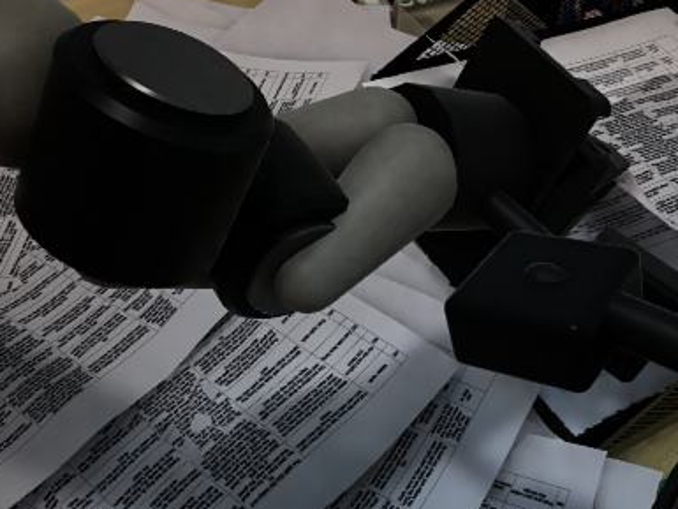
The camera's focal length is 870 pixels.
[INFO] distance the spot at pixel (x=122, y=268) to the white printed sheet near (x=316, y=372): 0.284 m
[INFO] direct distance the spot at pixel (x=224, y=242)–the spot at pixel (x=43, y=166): 0.062 m
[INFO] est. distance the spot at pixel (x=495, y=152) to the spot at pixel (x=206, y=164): 0.130 m
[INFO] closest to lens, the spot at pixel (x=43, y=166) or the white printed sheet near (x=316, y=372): the spot at pixel (x=43, y=166)
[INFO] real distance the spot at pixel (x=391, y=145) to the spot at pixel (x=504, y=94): 0.071 m
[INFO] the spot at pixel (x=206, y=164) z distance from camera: 0.238 m
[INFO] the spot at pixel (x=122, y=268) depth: 0.253 m
